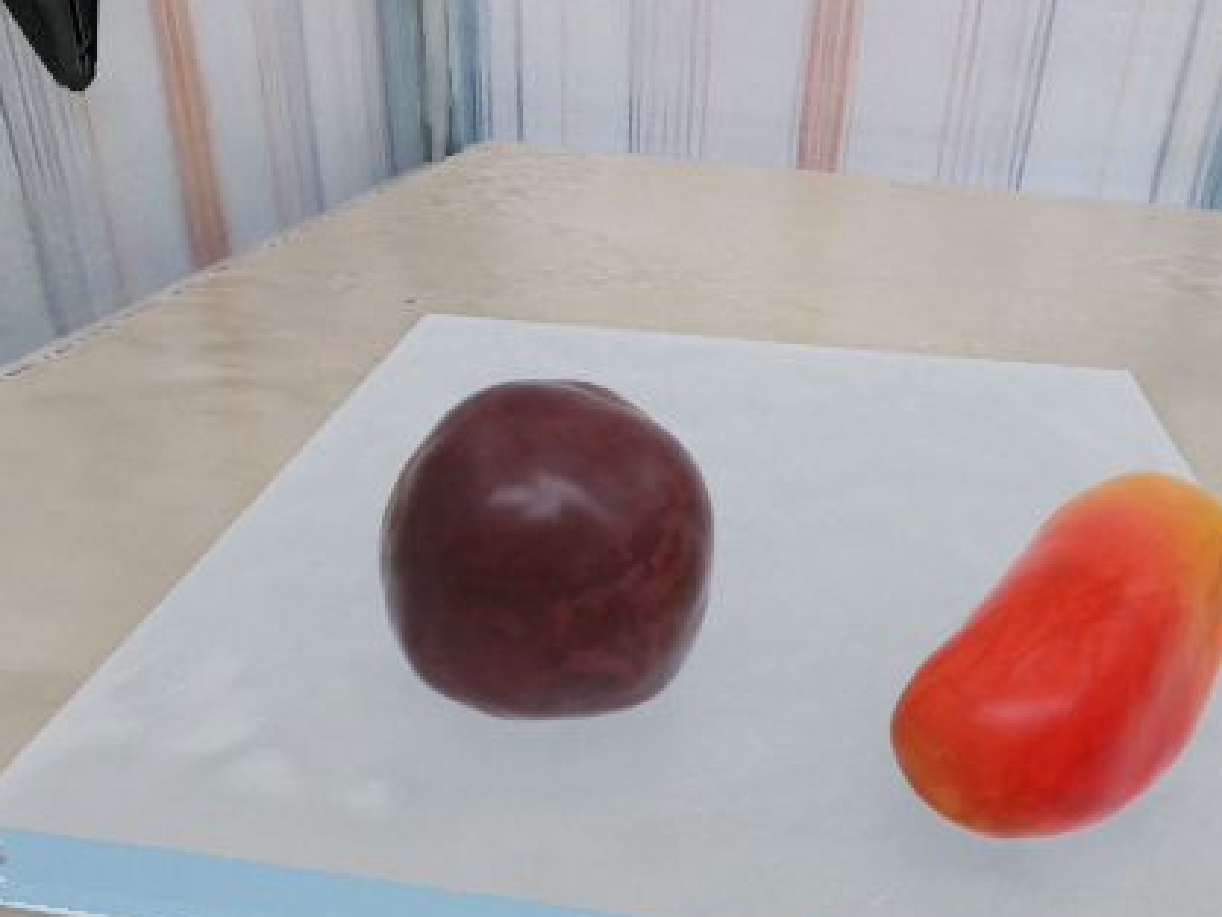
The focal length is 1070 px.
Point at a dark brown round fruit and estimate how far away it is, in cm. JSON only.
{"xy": [559, 583], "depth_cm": 20.4}
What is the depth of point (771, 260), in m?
0.554
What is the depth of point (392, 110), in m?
0.803
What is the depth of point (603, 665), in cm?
21.1
